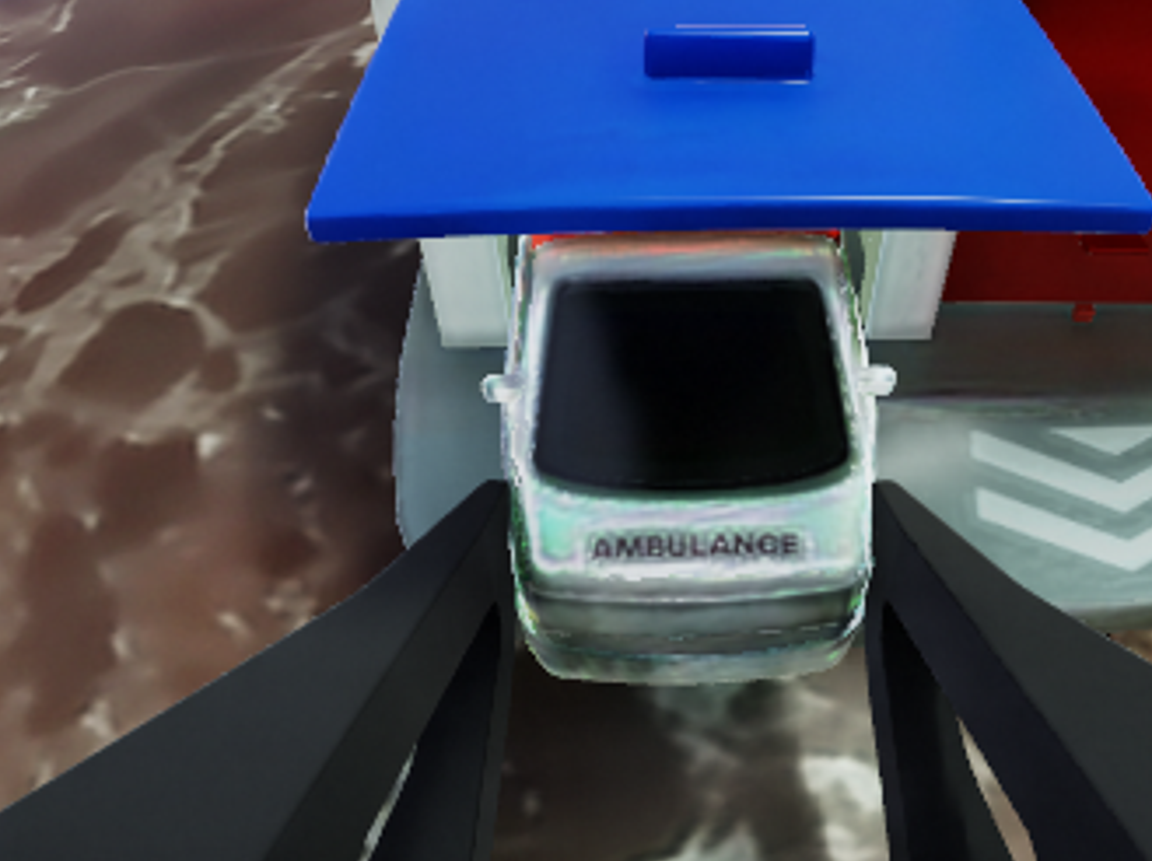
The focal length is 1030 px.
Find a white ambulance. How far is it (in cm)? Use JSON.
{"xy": [705, 428], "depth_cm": 11.3}
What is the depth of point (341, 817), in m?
0.060
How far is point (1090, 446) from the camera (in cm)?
15.8
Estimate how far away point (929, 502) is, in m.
0.154
